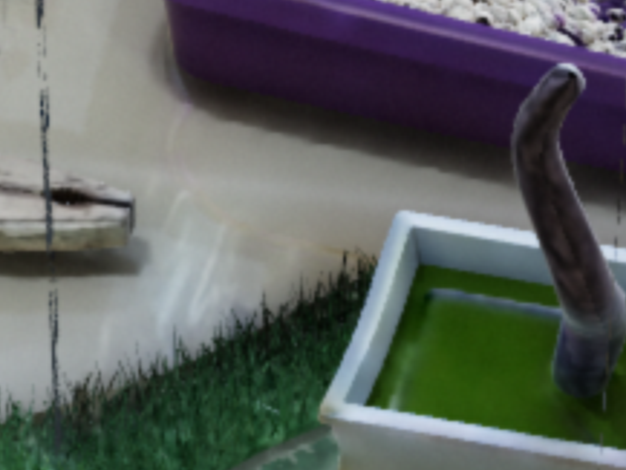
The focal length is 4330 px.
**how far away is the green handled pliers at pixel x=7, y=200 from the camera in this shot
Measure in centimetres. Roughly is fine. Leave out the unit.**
110

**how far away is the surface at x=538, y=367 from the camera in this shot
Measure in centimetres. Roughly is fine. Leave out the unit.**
103

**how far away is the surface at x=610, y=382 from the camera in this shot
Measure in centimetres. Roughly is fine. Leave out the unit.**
102

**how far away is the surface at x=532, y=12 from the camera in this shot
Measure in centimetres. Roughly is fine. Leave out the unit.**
116

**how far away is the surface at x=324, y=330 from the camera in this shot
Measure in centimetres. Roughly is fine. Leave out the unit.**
107

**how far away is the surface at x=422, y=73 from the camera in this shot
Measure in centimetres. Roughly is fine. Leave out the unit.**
113

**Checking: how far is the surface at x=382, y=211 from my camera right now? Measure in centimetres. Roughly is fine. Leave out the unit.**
112

